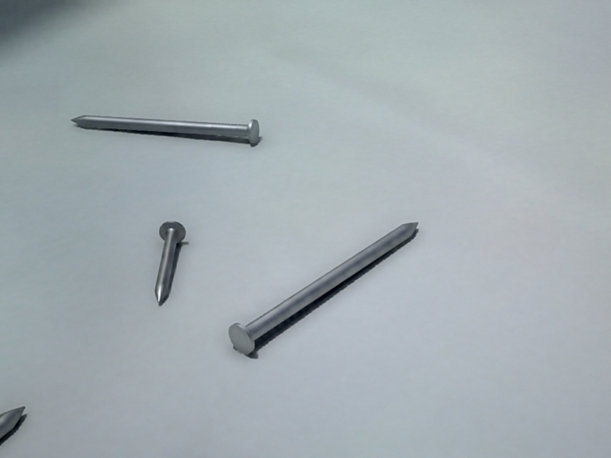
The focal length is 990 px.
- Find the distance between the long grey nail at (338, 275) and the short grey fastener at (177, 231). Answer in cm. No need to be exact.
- 4 cm
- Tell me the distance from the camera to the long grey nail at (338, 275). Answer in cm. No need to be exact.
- 21 cm
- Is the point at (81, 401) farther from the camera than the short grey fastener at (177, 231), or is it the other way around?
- the short grey fastener at (177, 231)
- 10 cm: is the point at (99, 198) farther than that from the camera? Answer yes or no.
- yes
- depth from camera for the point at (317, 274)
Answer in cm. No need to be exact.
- 22 cm
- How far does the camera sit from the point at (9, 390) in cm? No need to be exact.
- 19 cm
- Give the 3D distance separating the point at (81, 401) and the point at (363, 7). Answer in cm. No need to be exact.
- 22 cm
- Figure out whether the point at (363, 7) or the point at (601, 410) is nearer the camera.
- the point at (601, 410)
